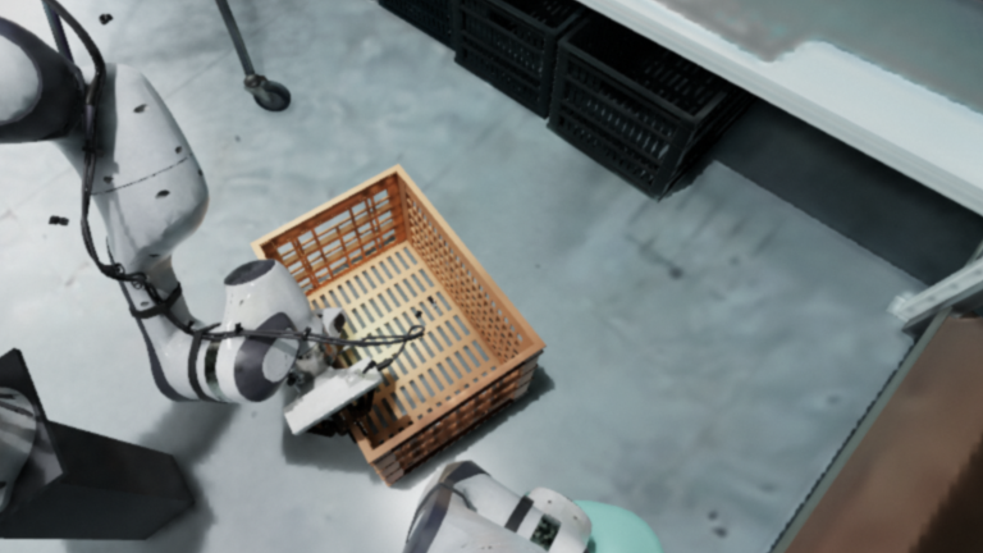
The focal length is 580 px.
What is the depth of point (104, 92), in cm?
53.9
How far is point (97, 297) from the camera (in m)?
1.41
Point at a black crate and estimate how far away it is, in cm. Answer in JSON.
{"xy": [585, 87], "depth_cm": 128.4}
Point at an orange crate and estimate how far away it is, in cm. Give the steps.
Pixel: (462, 423)
Edge pixels: (343, 193), (471, 429)
Apparent span = √((471 - 343)² + (429 - 193)²) = 268 px
Actual span ≈ 51.1 cm
Distance from the camera = focal length · actual span / apparent span = 580 · 51.1 / 268 = 110.6 cm
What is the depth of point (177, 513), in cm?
114.7
